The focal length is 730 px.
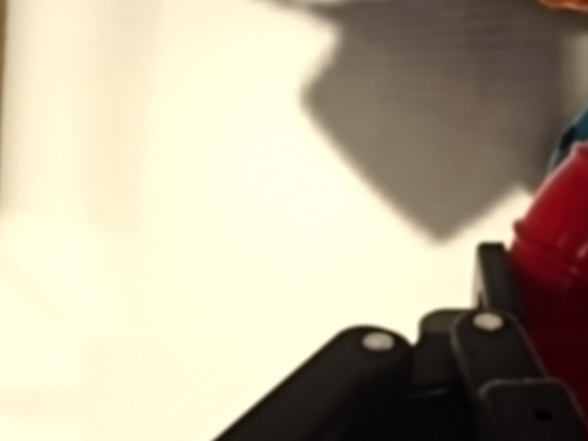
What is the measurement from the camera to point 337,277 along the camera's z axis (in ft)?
0.912

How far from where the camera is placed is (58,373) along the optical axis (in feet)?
0.995

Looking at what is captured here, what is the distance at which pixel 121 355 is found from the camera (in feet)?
0.977

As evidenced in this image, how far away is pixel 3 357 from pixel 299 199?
13.4 cm

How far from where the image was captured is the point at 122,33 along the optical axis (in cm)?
25.6

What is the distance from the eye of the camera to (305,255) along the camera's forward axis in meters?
0.276

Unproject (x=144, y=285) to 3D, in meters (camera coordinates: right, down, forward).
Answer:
(-0.055, 0.025, 0.287)

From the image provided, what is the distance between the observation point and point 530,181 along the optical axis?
0.847 ft

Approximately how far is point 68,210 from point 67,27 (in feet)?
0.213

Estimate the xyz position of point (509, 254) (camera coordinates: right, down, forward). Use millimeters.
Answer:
(46, 7, 151)

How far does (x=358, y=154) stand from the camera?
261mm

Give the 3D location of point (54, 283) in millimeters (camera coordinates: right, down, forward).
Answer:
(-89, 24, 290)

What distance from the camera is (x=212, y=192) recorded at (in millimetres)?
272

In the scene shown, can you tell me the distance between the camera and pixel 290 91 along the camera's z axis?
256 mm

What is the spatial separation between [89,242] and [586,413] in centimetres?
19.4
